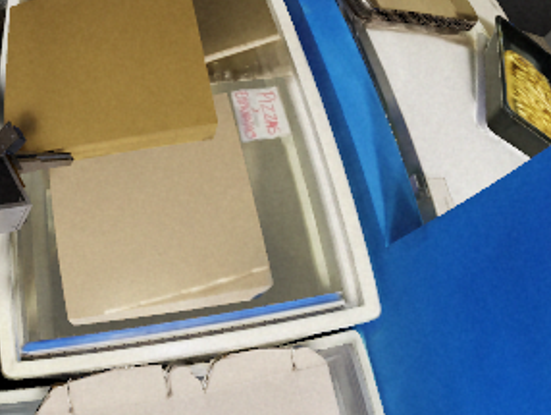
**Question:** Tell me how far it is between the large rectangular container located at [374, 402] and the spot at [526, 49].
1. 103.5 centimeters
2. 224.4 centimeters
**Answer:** 1. 103.5 centimeters

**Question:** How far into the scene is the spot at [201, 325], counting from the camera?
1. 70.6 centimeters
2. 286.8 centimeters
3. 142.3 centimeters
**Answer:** 1. 70.6 centimeters

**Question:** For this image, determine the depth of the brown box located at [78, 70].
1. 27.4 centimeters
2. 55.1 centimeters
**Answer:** 2. 55.1 centimeters

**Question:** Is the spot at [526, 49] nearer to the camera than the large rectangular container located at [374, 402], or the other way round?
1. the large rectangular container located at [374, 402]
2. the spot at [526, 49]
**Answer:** 1. the large rectangular container located at [374, 402]

